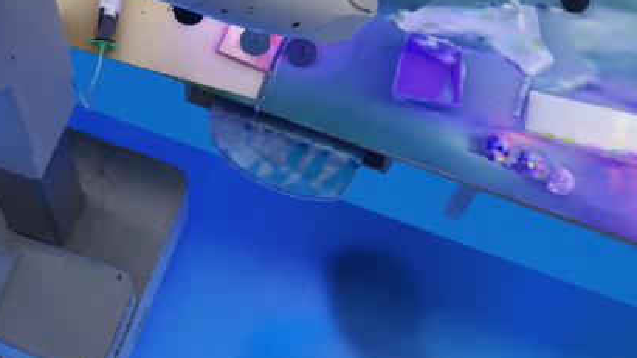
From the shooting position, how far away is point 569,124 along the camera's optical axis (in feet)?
6.527

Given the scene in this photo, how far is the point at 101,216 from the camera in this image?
2368 mm

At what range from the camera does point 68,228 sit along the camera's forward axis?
7.664 feet

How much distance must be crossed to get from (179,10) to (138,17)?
0.233ft

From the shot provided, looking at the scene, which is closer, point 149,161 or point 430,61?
point 430,61

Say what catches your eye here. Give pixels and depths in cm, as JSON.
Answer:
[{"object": "syringe", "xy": [112, 11], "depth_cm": 196.8}, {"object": "white box", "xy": [543, 115], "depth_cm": 199.0}, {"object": "pink block", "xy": [262, 64], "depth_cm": 197.4}, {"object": "purple box", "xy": [419, 70], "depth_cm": 201.7}, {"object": "cardboard sheet", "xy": [183, 45], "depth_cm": 198.5}]

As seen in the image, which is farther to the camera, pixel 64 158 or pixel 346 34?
pixel 64 158

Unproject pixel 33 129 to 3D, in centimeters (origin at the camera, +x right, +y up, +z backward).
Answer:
(-42.3, 7.4, -170.8)

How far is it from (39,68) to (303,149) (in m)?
0.536

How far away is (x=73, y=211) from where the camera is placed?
7.617 ft

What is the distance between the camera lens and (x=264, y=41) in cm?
197.9

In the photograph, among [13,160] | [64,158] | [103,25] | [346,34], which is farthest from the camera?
[64,158]

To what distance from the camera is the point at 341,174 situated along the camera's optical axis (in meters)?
1.997

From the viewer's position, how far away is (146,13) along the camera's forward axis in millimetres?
1999

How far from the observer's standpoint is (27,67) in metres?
1.570

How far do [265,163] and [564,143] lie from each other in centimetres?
53.2

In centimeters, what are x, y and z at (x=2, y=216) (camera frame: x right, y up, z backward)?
(-64.4, -7.6, -235.0)

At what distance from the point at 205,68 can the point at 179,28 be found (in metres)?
0.089
